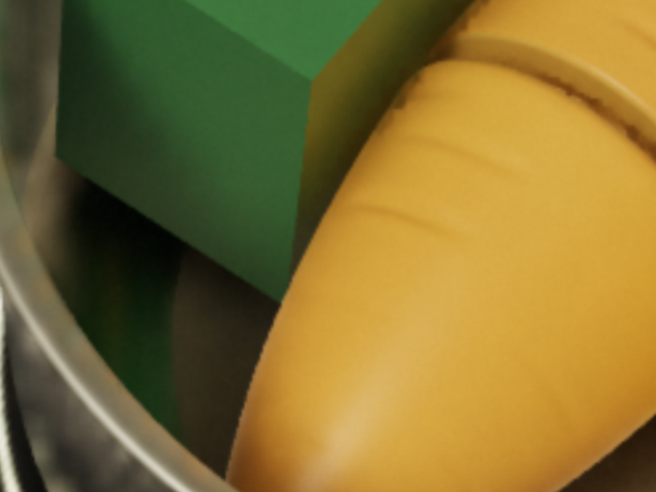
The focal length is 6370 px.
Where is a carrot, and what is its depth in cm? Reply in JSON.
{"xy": [410, 370], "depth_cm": 54.1}
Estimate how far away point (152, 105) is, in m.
0.563
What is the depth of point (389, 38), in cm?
55.6
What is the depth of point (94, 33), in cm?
56.0
